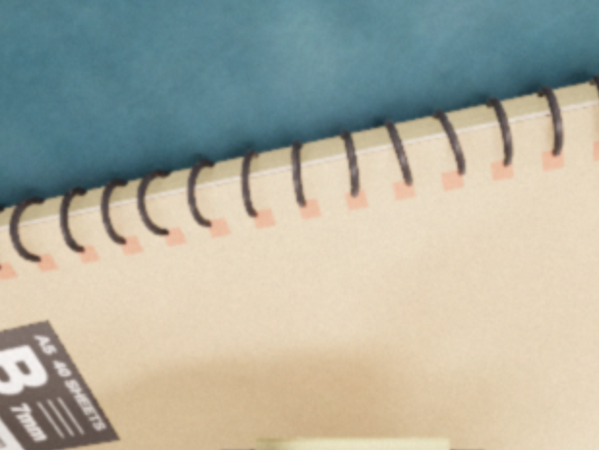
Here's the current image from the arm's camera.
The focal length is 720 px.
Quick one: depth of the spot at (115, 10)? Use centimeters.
Roughly 12.1 centimeters.
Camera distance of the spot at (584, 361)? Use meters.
Roughly 0.143 meters.
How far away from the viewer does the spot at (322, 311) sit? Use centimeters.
Roughly 14.0 centimeters.
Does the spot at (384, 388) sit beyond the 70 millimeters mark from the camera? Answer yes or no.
Yes.
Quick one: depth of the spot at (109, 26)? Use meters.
Roughly 0.123 meters.
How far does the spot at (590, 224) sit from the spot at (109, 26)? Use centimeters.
Roughly 8.9 centimeters.
